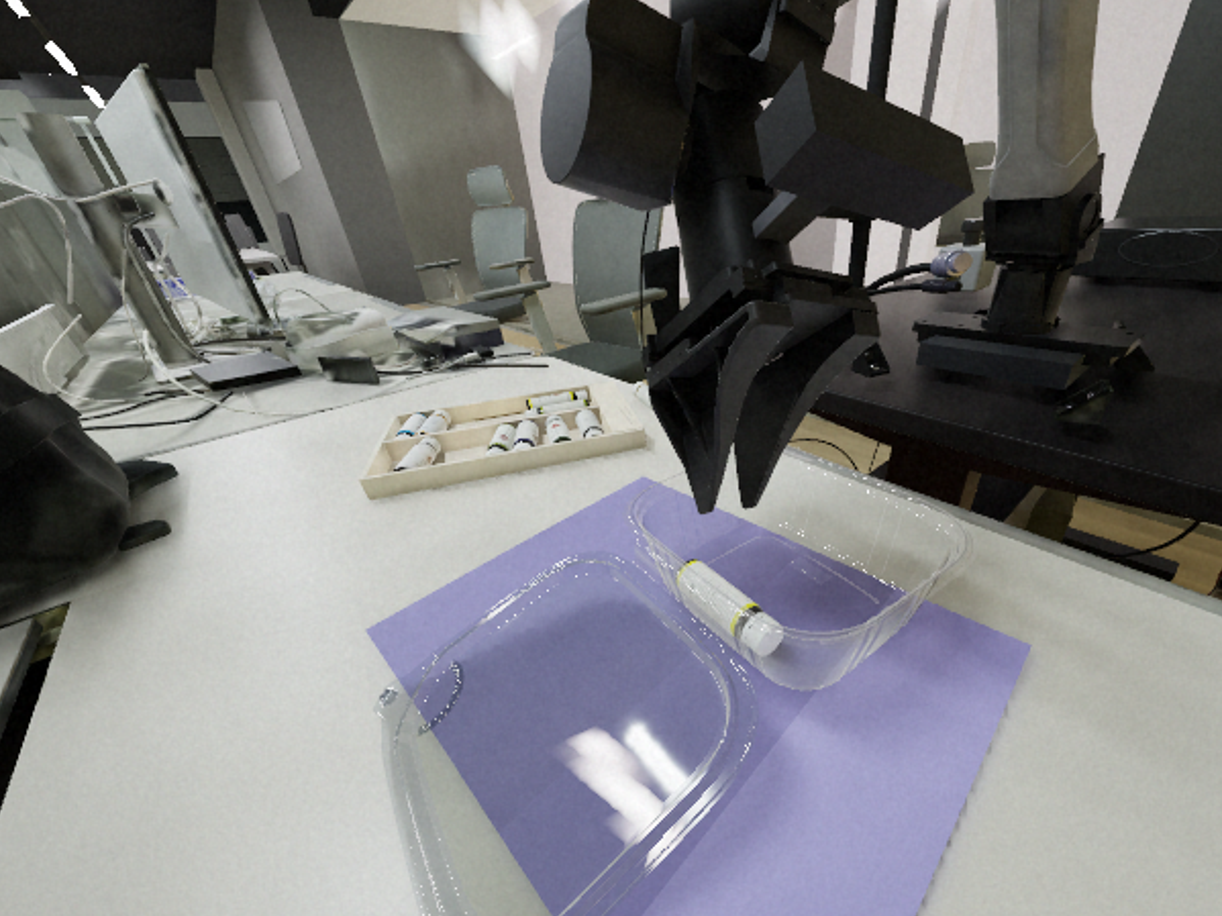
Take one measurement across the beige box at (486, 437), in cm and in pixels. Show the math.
Physical size ≈ 28.3 cm
Edge pixels: (369, 460), (632, 410)
Size in the image = √((632 − 369)² + (460 − 410)²) = 268 px
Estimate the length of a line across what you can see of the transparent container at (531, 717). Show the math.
Physical size ≈ 33.1 cm
Edge pixels: (412, 885), (841, 465)
Size in the image = √((841 − 412)² + (885 − 465)²) = 600 px
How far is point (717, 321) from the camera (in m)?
0.240
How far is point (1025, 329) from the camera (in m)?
0.494
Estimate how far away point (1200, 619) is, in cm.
29.0
